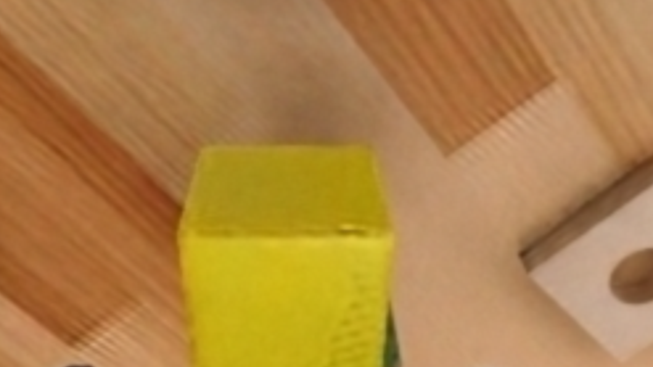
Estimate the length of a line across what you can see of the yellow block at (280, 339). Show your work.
Real size ≈ 2.7 cm
Edge pixels: (191, 339), (385, 339)
Size in pixels = 385 − 191 = 194 px
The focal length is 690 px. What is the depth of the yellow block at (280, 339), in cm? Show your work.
Depth = focal length × real size ÷ size in pixels = 690 × 2.7 ÷ 194 = 9.6 cm
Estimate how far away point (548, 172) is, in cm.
17.4
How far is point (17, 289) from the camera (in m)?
0.195
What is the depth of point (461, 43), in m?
0.156
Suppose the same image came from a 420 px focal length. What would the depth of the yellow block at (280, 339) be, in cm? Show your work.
Depth = focal length × real size ÷ size in pixels = 420 × 2.7 ÷ 194 = 5.8 cm
